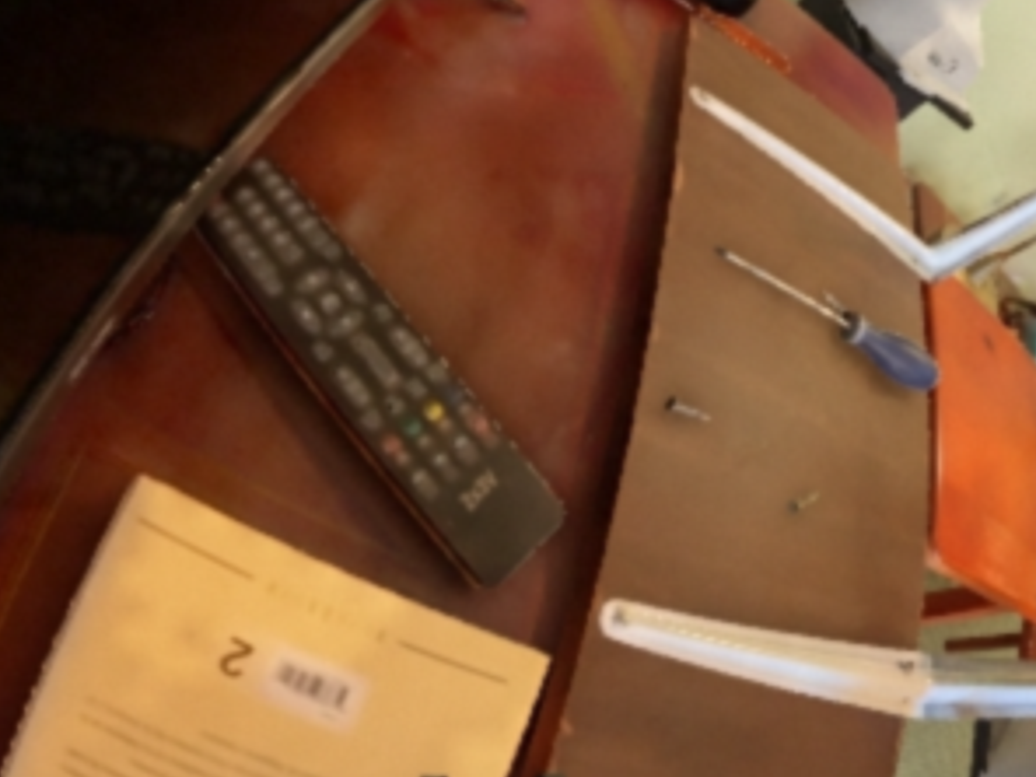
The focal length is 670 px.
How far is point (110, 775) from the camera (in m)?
0.16
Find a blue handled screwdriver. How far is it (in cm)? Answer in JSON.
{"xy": [918, 369], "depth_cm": 34.1}
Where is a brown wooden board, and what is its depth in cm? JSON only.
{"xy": [775, 624], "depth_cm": 27.7}
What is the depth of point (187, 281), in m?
0.27
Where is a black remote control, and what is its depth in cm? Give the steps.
Position in the image: (449, 442)
Opposite edges: (329, 410), (419, 334)
Span in pixels = sqrt((419 - 329)^2 + (410 - 334)^2) = 118 px
True span: about 4.9 cm
Distance from the camera = focal length * true span / span in pixels = 670 * 4.9 / 118 = 27.8 cm
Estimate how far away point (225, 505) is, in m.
0.24
